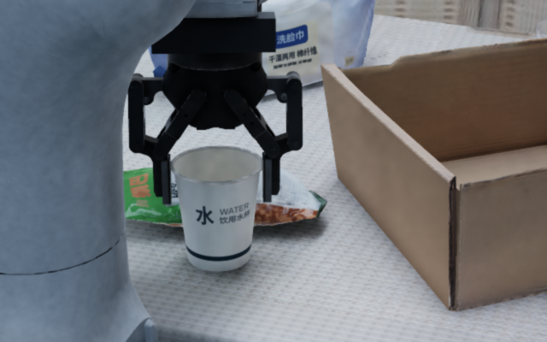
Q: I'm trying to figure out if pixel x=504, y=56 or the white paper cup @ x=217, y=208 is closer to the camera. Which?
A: the white paper cup @ x=217, y=208
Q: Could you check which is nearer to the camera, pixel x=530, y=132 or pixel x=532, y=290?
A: pixel x=532, y=290
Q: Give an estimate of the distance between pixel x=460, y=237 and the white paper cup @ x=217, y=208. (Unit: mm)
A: about 193 millimetres
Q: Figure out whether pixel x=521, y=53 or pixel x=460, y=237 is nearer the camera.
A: pixel x=460, y=237
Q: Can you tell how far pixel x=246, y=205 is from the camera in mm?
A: about 1028 millimetres
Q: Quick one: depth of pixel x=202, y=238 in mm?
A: about 1034 millimetres
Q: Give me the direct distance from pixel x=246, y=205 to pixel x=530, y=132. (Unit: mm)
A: about 358 millimetres
